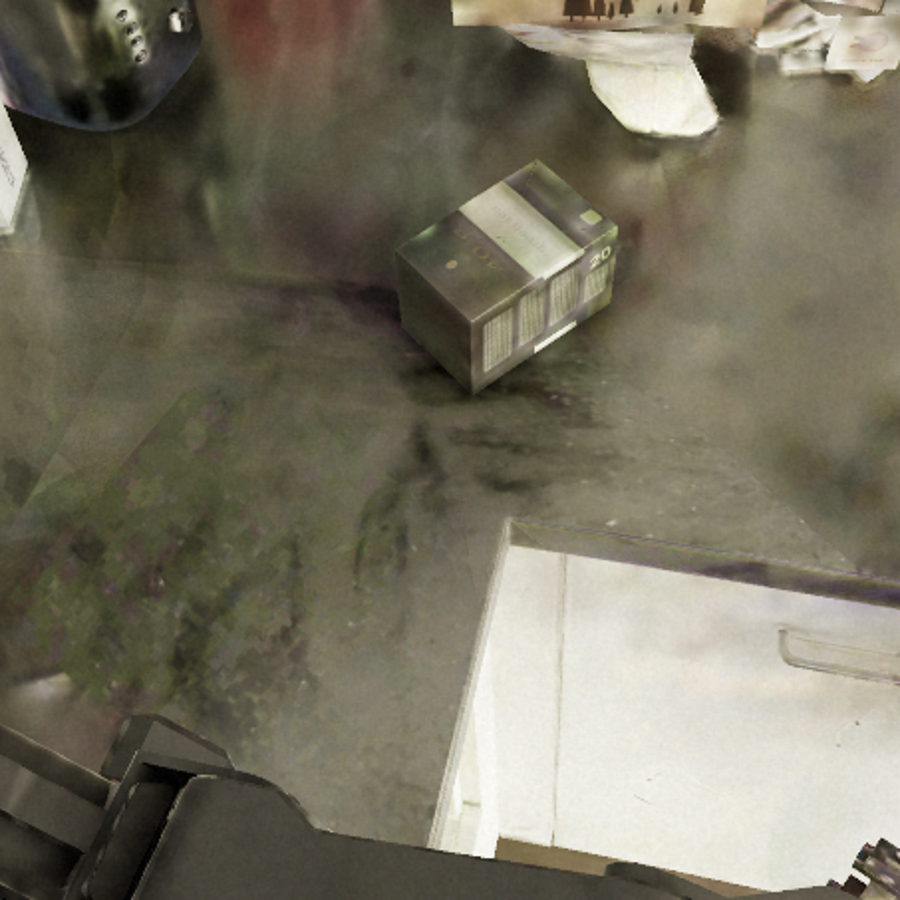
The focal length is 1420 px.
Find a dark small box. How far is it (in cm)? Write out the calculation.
Position in the image: (531, 227)
Opposite edges: (411, 337), (599, 211)
Apparent size = sqrt((599 - 411)^2 + (337 - 211)^2) = 226 px
Actual size ≈ 16.1 cm
Distance from the camera = focal length * actual size / apparent size = 1420 * 16.1 / 226 = 101.2 cm
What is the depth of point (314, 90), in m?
1.199
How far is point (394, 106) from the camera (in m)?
1.182
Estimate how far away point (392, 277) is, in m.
1.081
